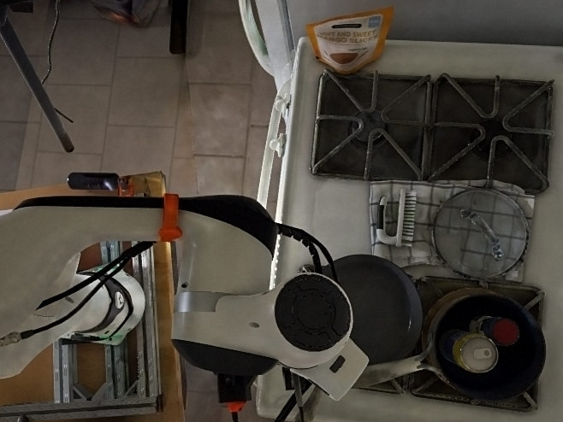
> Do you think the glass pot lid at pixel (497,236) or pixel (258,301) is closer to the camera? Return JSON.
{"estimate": "pixel (258,301)"}
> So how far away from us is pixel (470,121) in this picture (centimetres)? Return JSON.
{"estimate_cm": 95.5}
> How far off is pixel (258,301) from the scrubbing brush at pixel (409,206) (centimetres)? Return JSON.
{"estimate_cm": 52.5}
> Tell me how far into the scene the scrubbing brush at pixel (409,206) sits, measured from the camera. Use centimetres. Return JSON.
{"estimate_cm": 87.8}
